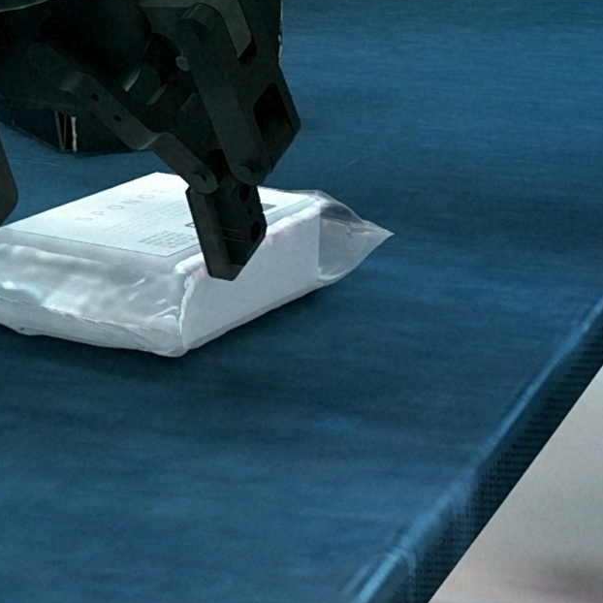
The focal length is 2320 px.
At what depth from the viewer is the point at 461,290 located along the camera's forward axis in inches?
31.90

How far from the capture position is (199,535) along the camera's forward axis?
1.921 feet

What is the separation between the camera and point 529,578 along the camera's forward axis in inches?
94.78

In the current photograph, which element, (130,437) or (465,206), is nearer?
(130,437)

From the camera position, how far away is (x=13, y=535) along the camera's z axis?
1.907 ft

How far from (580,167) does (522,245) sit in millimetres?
142

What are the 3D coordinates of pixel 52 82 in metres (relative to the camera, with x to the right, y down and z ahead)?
(-0.073, -0.064, 0.681)

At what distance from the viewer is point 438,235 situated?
2.897ft

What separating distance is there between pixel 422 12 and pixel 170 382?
0.728m

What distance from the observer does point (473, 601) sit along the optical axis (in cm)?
234.5

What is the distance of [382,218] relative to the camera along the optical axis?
905mm

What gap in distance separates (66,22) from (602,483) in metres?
2.073

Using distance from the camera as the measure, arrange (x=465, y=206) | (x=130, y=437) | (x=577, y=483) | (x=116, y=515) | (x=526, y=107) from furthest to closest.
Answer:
(x=577, y=483) → (x=526, y=107) → (x=465, y=206) → (x=130, y=437) → (x=116, y=515)

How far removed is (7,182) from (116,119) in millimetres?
95

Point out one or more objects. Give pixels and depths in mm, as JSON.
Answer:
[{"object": "white plastic package", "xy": [126, 279], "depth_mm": 716}]

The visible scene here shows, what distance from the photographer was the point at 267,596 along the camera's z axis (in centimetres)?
55.0

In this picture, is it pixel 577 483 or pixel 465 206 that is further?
pixel 577 483

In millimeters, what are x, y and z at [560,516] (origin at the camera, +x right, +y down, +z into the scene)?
(288, 238, 2579)
